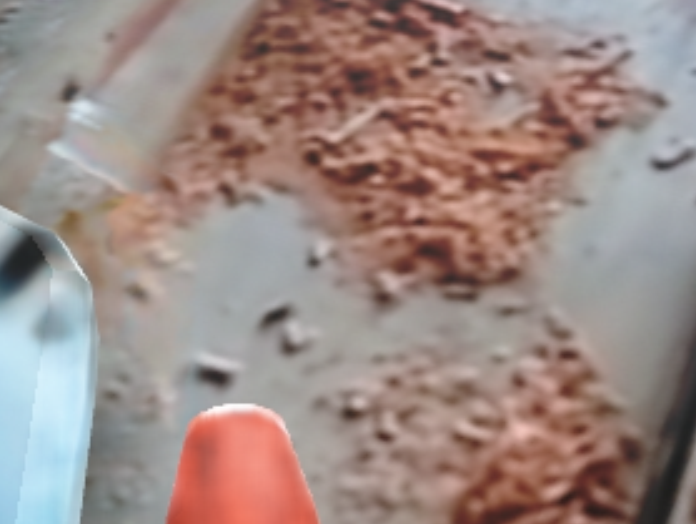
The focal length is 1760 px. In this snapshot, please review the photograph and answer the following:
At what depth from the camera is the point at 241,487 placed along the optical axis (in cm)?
22.7

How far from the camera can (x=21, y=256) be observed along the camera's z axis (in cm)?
34.0

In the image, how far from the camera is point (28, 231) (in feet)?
1.132

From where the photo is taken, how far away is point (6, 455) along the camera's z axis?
0.308 meters

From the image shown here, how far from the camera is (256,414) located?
0.238 meters
